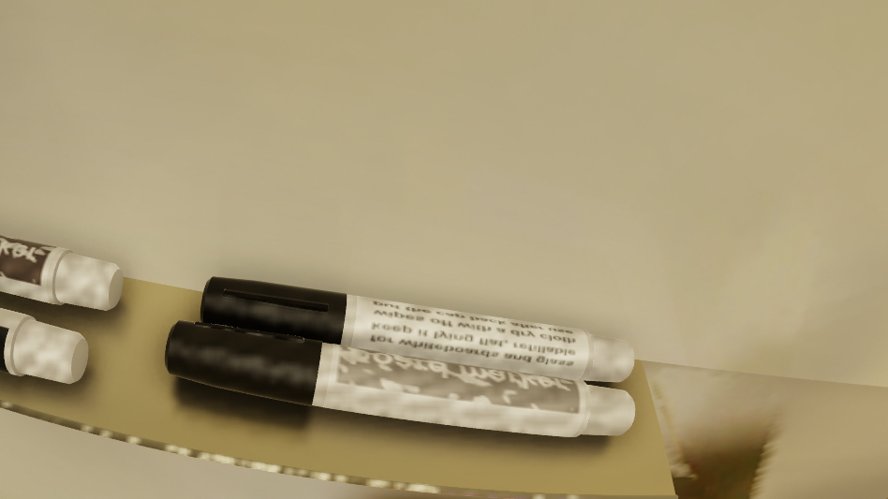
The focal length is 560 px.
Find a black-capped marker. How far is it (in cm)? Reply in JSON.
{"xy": [405, 387], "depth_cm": 14.4}
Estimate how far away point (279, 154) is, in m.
0.14
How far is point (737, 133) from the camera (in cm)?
12.1
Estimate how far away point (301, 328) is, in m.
0.15
